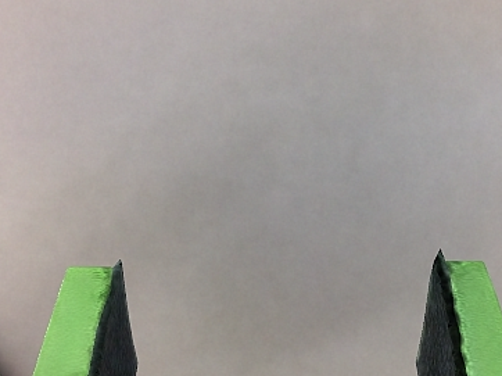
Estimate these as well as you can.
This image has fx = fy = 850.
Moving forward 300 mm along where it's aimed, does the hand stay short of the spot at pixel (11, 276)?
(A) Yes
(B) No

(B)

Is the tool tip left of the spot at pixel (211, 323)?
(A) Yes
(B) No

(B)

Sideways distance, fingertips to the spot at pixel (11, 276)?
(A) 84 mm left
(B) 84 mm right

(A)

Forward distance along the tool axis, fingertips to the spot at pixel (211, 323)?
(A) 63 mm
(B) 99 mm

(B)

